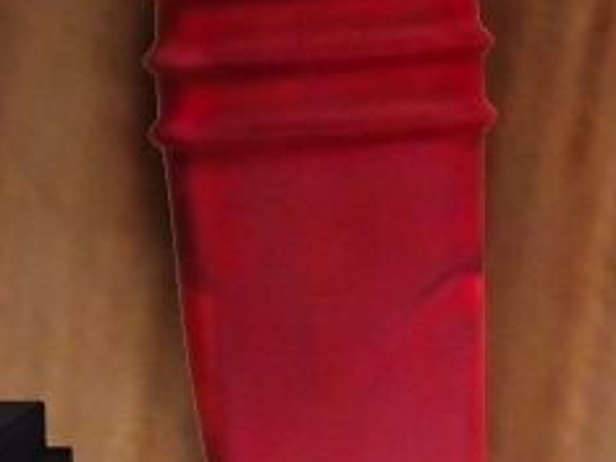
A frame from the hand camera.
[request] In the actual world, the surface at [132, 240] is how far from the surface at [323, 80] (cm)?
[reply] 2.6cm
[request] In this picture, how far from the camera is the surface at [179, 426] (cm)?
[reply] 16.0cm
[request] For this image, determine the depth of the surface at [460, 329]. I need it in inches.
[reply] 5.6in
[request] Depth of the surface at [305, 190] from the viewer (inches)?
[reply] 5.6in
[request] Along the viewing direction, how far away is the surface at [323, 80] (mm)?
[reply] 141mm
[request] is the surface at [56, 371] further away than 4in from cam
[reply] yes
